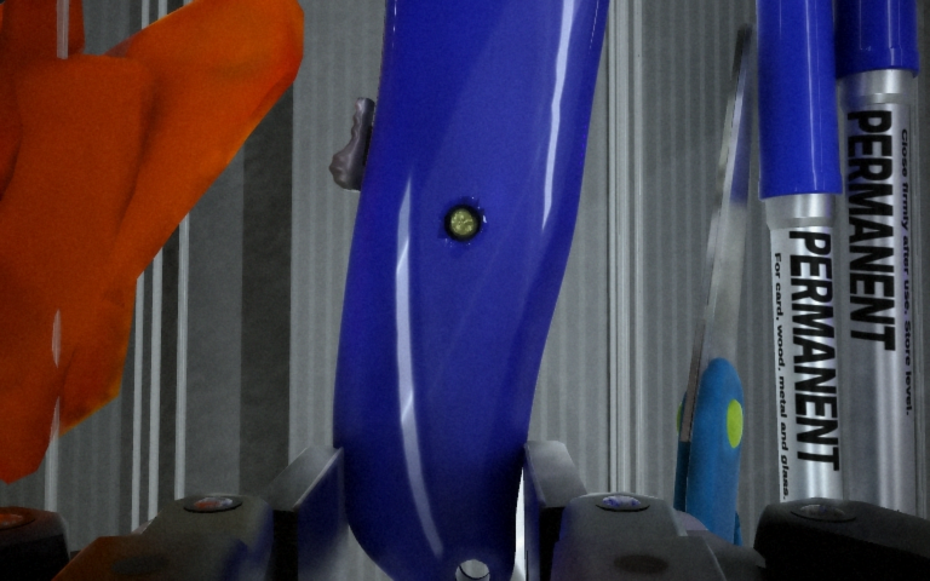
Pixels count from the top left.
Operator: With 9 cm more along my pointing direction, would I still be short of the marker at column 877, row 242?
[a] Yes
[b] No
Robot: b
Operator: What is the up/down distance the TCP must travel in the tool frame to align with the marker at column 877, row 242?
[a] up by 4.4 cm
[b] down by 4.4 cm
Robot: a
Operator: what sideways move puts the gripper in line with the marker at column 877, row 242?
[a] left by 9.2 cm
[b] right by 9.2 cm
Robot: b
